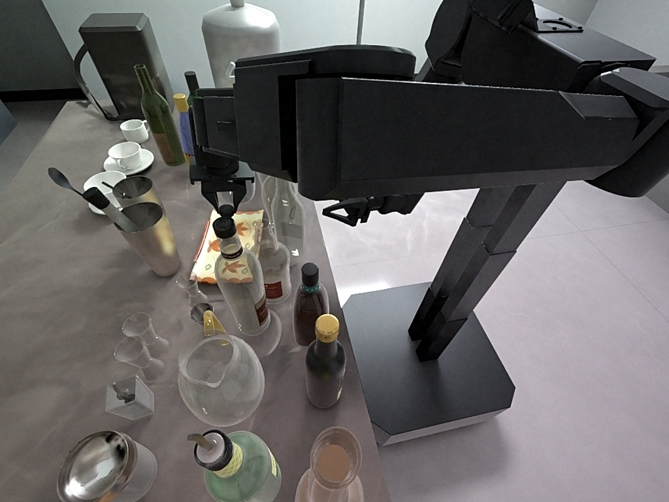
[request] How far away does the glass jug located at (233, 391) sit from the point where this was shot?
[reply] 48.2 cm
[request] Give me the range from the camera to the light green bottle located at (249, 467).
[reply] 34.7 cm
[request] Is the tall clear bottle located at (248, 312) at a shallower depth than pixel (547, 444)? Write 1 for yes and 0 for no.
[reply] 1
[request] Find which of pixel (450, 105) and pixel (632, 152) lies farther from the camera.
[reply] Pixel (632, 152)
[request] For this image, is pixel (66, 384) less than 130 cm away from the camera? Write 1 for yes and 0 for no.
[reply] 1
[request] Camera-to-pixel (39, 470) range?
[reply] 51.4 cm
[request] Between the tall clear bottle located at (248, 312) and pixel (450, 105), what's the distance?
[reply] 49.6 cm
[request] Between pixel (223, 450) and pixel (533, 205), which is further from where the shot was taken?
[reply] Pixel (533, 205)
